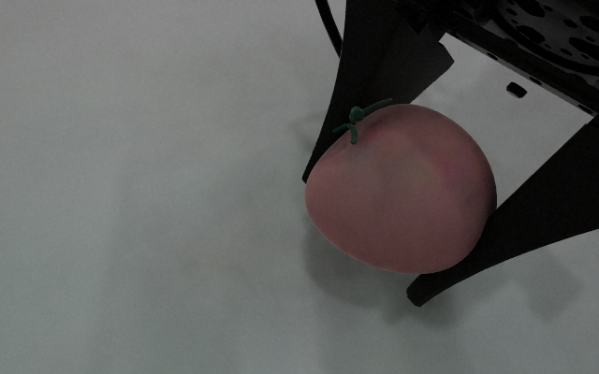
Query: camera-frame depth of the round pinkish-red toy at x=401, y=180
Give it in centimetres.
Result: 8.4
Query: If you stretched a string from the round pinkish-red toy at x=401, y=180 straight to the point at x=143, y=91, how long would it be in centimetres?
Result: 21.3
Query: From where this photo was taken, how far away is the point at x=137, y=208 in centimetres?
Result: 18.2
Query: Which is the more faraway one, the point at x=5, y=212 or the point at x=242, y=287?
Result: point at x=5, y=212
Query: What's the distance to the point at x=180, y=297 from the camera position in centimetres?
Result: 15.5
